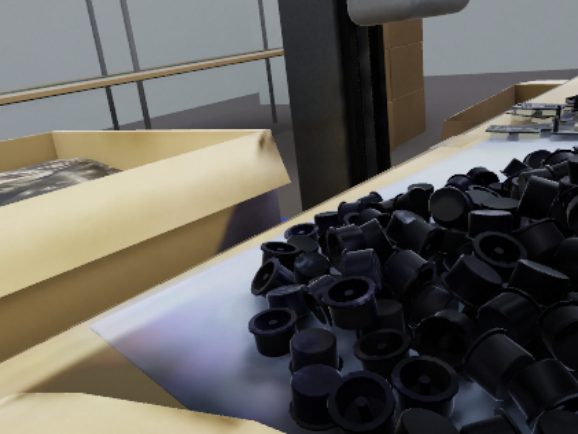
the circuit board at [499, 133] z distance from camera (mm) = 490
pixel [58, 153] depth (mm) = 583
camera depth of pixel [451, 291] (mm) = 192
nearest to cam (pixel [456, 181]|pixel [567, 275]) = pixel [567, 275]
z offset pixel [372, 165] from pixel [326, 392] (mm) = 595
